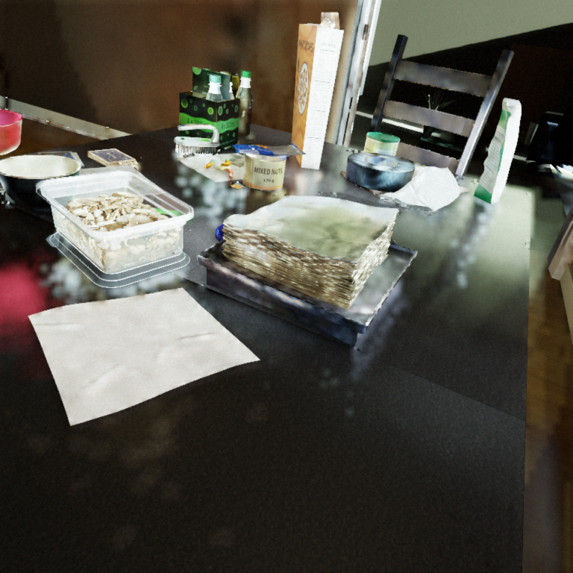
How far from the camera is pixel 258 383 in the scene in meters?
0.398

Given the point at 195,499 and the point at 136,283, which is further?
the point at 136,283

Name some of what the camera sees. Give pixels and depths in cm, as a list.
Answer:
- chair [430,119]: 150.4 cm
- black tray [295,307]: 48.4 cm
- white napkin [89,369]: 38.2 cm

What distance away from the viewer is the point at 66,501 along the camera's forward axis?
11.18 inches

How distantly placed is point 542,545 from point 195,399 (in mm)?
1149

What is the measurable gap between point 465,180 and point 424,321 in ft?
2.411

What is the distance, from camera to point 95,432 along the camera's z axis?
33.1 centimetres

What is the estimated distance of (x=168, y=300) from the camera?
48.8 cm

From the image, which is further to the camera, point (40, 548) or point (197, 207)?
point (197, 207)

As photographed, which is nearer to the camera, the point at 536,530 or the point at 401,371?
the point at 401,371

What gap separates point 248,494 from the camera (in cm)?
30.4

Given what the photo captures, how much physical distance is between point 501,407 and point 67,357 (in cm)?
41.6

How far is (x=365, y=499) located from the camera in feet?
1.025

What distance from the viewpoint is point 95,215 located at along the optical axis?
55.8 centimetres

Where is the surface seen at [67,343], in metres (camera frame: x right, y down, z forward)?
(-0.211, 0.055, 0.407)

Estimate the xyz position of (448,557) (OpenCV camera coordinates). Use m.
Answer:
(0.109, 0.183, 0.284)

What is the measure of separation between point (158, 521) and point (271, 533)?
0.075 metres

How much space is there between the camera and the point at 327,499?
0.309m
